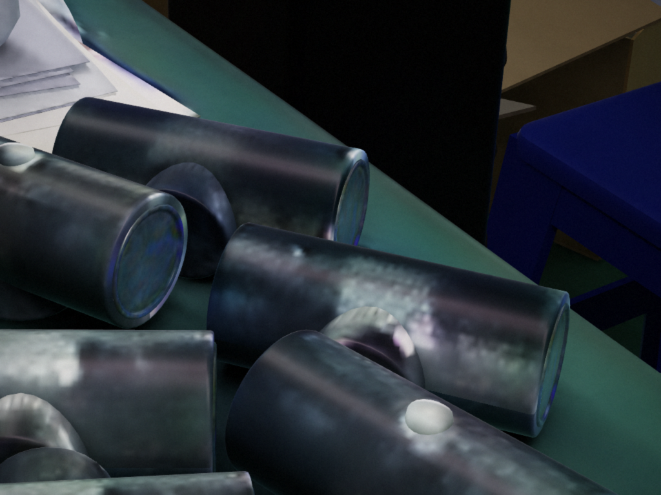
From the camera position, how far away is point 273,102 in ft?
2.361

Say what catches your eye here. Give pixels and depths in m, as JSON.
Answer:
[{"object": "flat rectangular sheet", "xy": [28, 86], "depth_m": 0.708}]

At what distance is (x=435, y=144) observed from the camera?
102.9cm

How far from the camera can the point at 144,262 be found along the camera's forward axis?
545 mm

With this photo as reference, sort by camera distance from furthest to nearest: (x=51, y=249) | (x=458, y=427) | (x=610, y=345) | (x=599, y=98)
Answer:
1. (x=599, y=98)
2. (x=610, y=345)
3. (x=51, y=249)
4. (x=458, y=427)

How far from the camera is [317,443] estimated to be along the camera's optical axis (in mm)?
449

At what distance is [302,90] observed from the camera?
0.952 m

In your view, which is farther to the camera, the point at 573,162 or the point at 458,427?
the point at 573,162

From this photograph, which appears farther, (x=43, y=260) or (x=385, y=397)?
(x=43, y=260)

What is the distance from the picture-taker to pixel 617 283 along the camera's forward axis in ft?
5.401

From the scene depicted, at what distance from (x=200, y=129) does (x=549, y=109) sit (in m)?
1.488

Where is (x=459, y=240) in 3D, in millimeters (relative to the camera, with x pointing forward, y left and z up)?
(628, -49, 3)

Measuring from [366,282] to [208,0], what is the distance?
52.0cm

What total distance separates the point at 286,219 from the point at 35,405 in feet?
0.463

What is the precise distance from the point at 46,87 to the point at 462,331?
27.6 centimetres

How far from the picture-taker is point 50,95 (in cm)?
70.5

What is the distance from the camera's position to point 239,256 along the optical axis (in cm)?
52.8

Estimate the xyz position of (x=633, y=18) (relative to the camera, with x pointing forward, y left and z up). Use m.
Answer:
(1.772, -0.326, 0.247)
